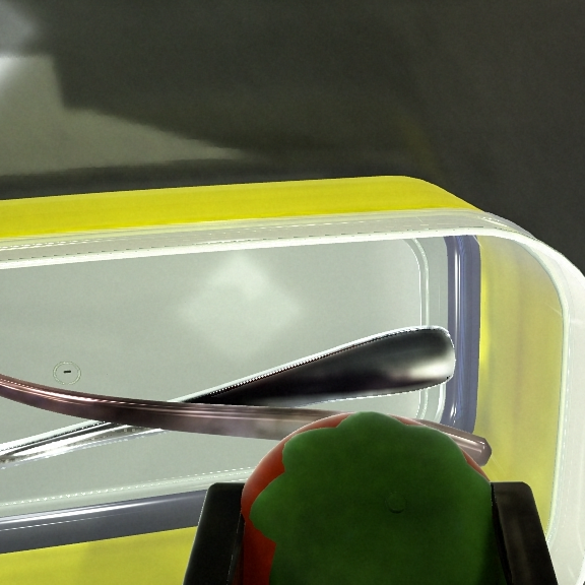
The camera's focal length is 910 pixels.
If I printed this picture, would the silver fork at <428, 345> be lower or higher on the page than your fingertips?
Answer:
higher
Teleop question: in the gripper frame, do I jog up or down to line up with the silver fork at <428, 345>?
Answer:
down
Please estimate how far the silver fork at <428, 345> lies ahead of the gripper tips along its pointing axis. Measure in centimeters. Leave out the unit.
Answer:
9.6
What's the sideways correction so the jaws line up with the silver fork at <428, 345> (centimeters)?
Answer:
1.7 right
